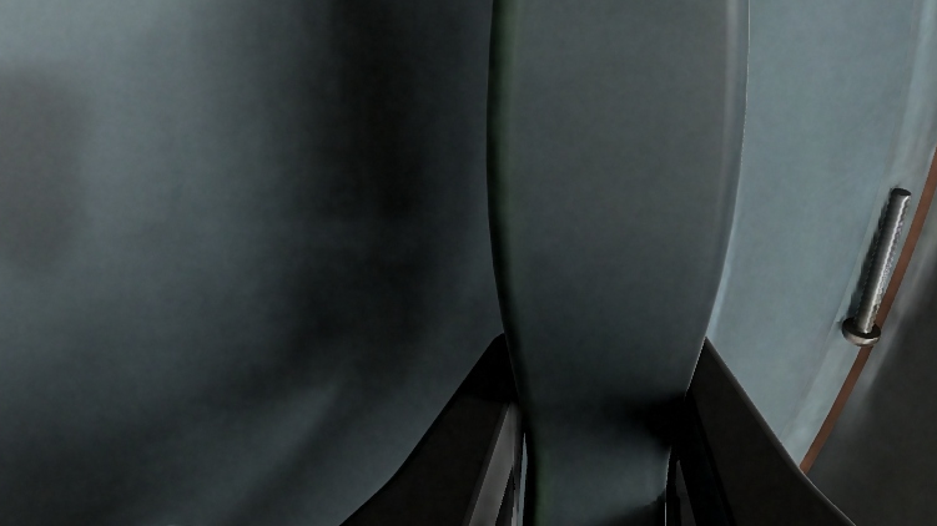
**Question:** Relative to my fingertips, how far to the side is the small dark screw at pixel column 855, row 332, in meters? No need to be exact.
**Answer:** Lining my fingers up with the small dark screw at pixel column 855, row 332 takes a sideways move of 0.05 meters right.

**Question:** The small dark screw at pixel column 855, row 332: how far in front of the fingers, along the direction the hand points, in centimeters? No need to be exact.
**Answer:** The remaining forward travel before the fingers are even with the small dark screw at pixel column 855, row 332 is 7 centimeters.

